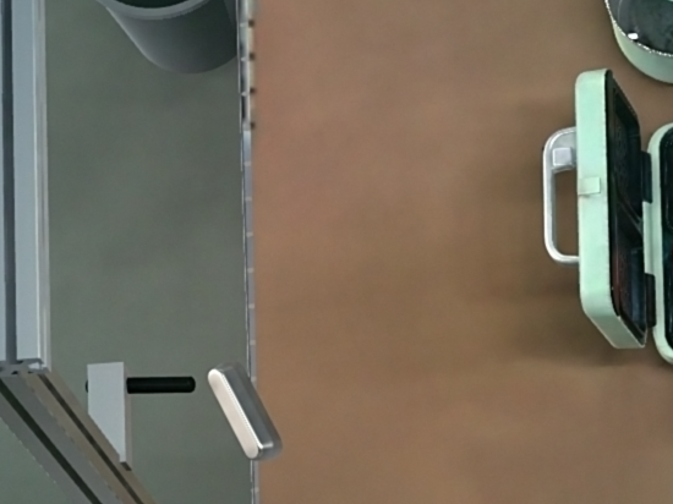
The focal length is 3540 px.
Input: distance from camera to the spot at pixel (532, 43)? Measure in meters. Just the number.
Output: 3.8
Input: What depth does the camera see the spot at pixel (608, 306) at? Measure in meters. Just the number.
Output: 3.5
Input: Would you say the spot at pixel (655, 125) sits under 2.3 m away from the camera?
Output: No
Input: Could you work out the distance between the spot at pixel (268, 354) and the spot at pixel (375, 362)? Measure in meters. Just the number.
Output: 0.1
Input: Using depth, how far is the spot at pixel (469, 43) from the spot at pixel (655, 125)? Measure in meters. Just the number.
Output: 0.2
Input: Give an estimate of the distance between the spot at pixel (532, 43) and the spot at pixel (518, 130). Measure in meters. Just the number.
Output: 0.1
